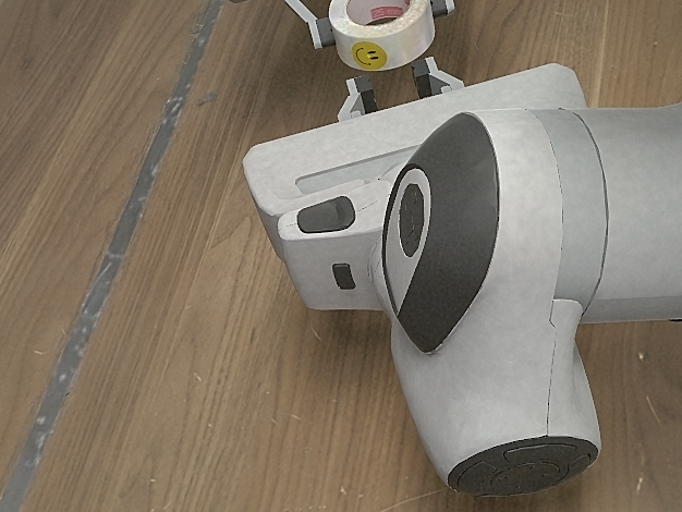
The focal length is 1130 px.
1. Need depth of the white roll near (401, 33) from the camera. Roughly is fine.
72 cm
2. Give me the depth of the yellow smiley sticker near (369, 56). Roughly is fine.
73 cm
3. Work out how much farther the surface at (270, 126) lies from the camera than the surface at (643, 182) does. Roughly is fine.
49 cm
